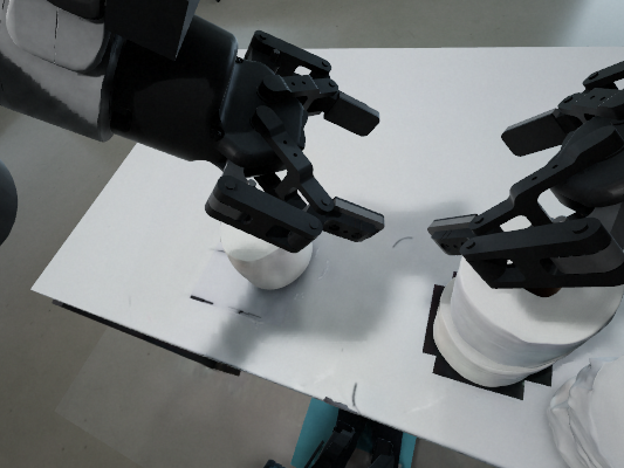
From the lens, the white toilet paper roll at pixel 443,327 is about 431 millimeters away.
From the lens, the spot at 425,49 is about 840 millimeters away.
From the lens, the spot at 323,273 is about 597 millimeters away.
